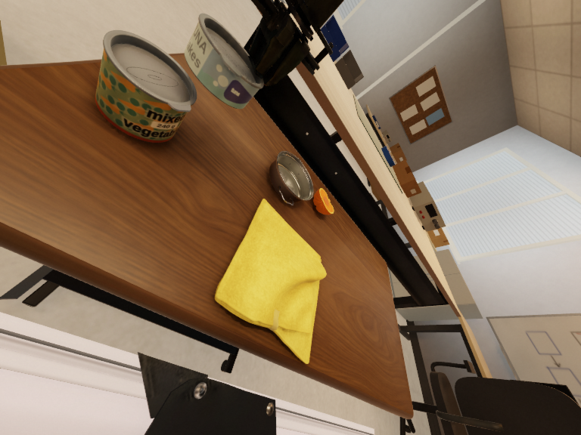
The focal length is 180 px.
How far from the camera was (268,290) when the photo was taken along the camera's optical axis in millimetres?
207

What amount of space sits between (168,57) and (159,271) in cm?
19.4

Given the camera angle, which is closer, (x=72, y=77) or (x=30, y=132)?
(x=30, y=132)

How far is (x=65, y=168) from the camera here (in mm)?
132

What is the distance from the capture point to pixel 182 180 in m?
0.196

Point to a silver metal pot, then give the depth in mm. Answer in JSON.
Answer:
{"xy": [283, 168], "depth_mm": 360}

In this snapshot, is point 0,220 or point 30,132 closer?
point 0,220

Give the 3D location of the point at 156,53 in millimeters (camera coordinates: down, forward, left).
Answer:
(-149, 167, 122)

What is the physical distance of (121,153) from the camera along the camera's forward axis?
0.532 ft

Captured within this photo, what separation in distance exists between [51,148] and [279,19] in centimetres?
19.6

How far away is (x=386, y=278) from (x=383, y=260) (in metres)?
0.062

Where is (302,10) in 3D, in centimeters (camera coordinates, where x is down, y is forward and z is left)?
(-16.3, 14.4, -0.9)

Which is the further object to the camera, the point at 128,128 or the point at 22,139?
the point at 128,128

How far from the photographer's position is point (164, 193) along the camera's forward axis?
0.177 meters

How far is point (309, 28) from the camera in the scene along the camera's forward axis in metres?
0.158

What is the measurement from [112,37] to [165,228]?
0.484 feet

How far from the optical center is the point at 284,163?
1.177 feet

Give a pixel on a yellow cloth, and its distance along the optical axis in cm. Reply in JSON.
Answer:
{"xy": [289, 266], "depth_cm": 24.7}

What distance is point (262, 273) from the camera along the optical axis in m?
0.215
